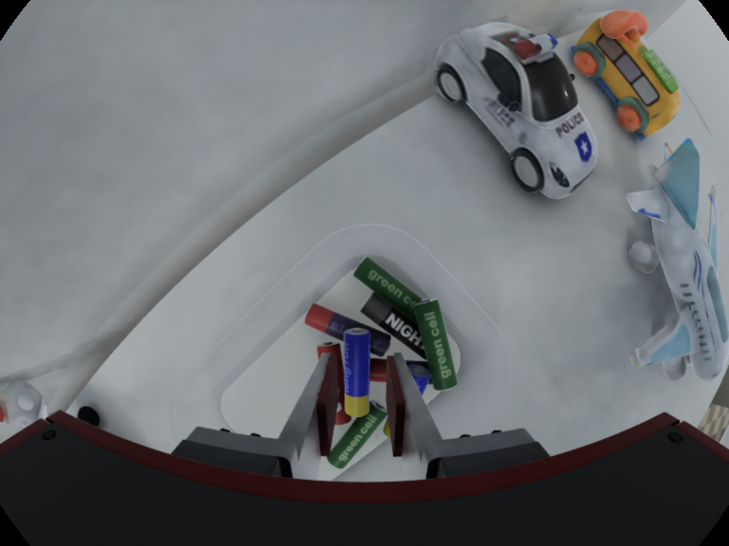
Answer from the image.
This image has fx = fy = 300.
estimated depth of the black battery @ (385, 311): 6.4 inches
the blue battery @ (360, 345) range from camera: 5.8 inches
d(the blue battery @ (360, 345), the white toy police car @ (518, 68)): 7.1 inches
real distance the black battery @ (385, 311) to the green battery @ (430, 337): 1.1 inches
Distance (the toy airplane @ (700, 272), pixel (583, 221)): 4.4 inches
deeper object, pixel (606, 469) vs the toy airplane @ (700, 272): the toy airplane @ (700, 272)
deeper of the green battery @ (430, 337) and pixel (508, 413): pixel (508, 413)
